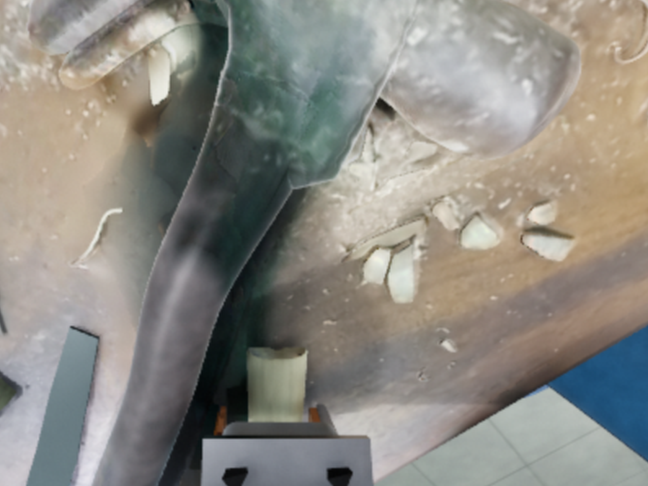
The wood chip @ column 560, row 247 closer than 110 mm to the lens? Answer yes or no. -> no
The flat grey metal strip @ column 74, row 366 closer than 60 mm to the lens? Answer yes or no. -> no
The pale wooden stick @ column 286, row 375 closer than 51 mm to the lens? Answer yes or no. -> no
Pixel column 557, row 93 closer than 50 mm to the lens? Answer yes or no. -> no
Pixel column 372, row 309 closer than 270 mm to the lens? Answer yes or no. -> yes
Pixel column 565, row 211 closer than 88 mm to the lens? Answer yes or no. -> no
